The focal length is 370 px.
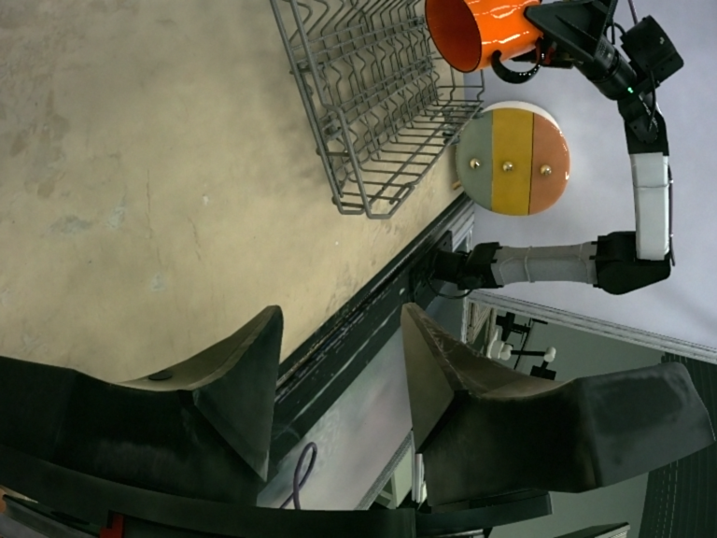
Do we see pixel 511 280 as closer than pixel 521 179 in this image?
Yes

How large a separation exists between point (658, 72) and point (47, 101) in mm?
589

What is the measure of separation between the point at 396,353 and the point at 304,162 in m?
0.46

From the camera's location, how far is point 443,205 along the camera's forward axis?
2.581 ft

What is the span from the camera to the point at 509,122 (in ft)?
2.13

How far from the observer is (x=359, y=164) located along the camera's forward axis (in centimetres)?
46.8

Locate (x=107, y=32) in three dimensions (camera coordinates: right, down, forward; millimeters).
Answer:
(-186, -176, 192)

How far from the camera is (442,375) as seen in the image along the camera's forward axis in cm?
8.1

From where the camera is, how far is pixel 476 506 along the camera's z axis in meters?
0.07

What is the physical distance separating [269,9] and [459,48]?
19.9cm

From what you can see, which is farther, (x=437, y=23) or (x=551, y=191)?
(x=551, y=191)

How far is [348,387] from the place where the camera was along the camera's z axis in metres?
0.60

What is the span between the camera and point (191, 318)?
324mm

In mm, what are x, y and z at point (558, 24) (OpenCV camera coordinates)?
(184, -224, 255)

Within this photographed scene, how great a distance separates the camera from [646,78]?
32.4 centimetres

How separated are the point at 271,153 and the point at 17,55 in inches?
10.30

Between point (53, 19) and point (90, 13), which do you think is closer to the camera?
point (53, 19)
